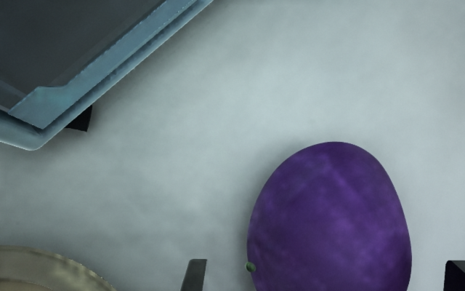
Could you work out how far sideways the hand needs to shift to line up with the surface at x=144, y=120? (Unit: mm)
Something like 84 millimeters left.
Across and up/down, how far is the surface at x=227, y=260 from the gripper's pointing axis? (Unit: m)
It's 0.038 meters left and 0.019 meters down.
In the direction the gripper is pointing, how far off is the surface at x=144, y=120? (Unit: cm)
Approx. 7.3 centimeters.
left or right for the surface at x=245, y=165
Left.
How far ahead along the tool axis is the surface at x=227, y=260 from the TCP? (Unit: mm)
47 millimeters ahead.
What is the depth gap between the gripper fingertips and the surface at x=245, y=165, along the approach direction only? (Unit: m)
That'd be 0.064 meters.
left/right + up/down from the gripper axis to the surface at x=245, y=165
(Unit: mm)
It's 28 millimeters left and 27 millimeters up in the gripper's frame.
